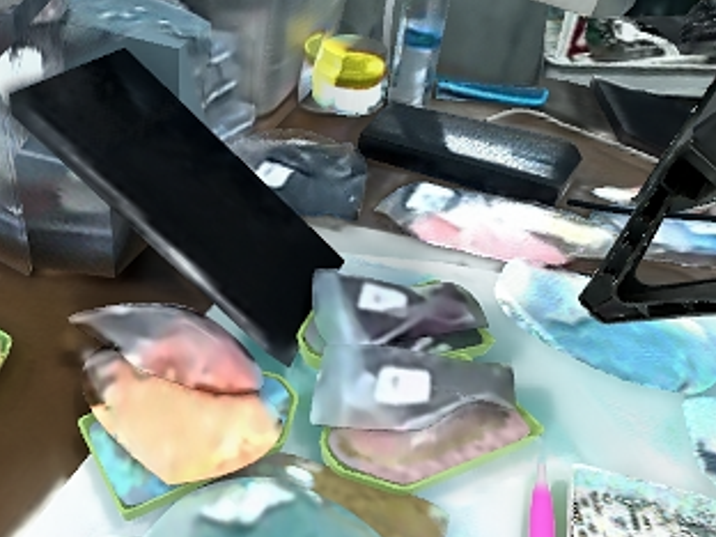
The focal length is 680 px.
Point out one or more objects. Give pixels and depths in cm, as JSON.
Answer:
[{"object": "black slab", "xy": [127, 143], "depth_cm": 28.7}, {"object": "white pink packet", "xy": [519, 237], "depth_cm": 37.4}, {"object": "apricot packet", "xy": [138, 418], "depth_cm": 23.2}]

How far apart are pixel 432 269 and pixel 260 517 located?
171 millimetres

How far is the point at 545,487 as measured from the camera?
24.5 centimetres

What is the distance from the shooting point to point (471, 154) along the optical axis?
0.426 meters

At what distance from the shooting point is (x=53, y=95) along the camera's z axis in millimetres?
273

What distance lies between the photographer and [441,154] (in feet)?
1.383

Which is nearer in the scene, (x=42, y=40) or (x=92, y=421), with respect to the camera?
(x=92, y=421)

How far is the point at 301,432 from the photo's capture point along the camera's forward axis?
0.842ft

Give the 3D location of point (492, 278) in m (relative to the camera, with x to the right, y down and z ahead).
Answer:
(0.062, 0.005, 0.351)

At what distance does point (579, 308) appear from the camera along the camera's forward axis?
332mm

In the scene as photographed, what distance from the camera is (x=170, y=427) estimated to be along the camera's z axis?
231 millimetres

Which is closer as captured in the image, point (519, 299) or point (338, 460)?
point (338, 460)

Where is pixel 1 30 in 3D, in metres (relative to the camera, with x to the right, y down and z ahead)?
(-0.143, -0.096, 0.252)

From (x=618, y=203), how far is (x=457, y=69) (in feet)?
0.604

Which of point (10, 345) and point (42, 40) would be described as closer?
point (10, 345)

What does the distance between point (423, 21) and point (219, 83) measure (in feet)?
0.490

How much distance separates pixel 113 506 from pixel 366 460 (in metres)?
0.087

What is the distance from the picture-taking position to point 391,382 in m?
0.264
